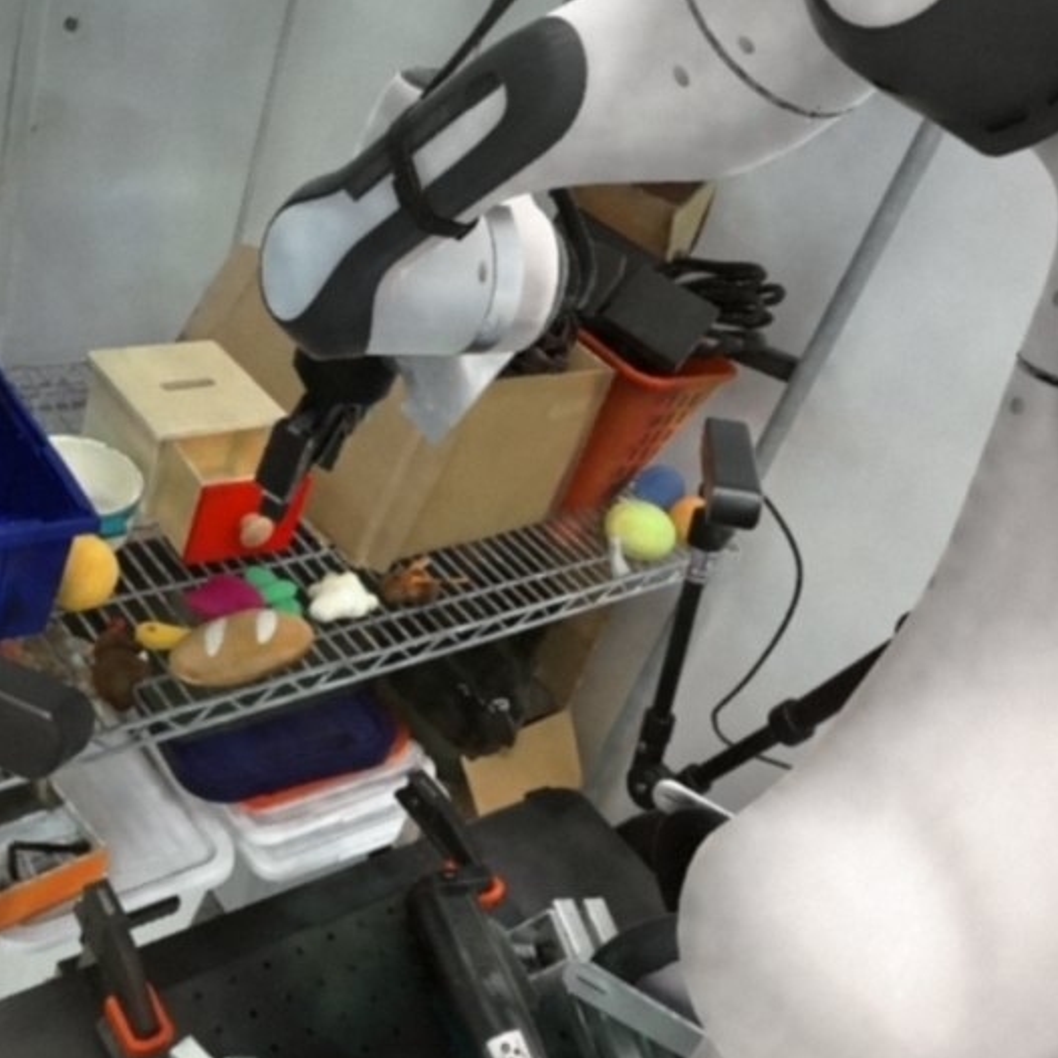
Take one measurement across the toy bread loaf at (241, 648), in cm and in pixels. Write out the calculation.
Physical size ≈ 5.9 cm
Edges: (230, 614), (252, 680)
Size in pixels = √((252 - 230)² + (680 - 614)²) = 70 px
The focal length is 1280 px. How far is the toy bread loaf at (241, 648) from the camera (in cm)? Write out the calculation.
Depth = focal length · physical size / size in pixels = 1280 · 5.9 / 70 = 107.9 cm
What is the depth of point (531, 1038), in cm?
77.5
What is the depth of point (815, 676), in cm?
152.8
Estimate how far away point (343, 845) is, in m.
1.52
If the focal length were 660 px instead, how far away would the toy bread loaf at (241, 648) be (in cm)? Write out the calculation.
Depth = focal length · physical size / size in pixels = 660 · 5.9 / 70 = 55.6 cm
